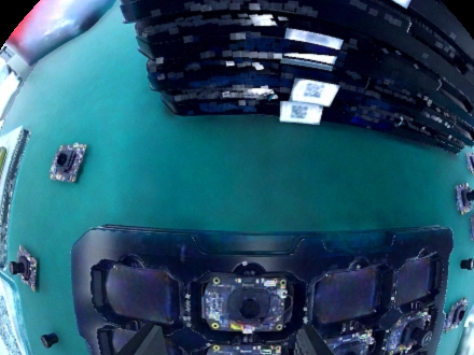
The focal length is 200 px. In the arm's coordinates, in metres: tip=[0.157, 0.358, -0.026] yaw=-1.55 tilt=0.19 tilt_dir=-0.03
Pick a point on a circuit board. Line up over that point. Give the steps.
Circuit board: pixel (403, 336)
Where the gripper would land: (231, 316)
Offset right in the picture ≈ 0.152 m
Offset up in the picture ≈ -0.050 m
Picture right, in the arm's axes = (cos(yaw), sin(yaw)) = (cos(-1.55), sin(-1.55)) = (0.021, -1.000)
Picture up, in the arm's axes = (-sin(yaw), cos(yaw)) = (1.000, 0.021)
Move = offset right × picture right + offset up × picture up = 0.152 × (0.021, -1.000) + (-0.050) × (1.000, 0.021) = (-0.047, -0.153) m
Goal = tip + move = (0.157, 0.358) + (-0.047, -0.153) = (0.110, 0.205) m
Distance to move = √((-0.047)² + (-0.153)²) = 0.160 m
Lined up to begin with (within 0.02 m)? 0.160 ≥ 0.02, so no
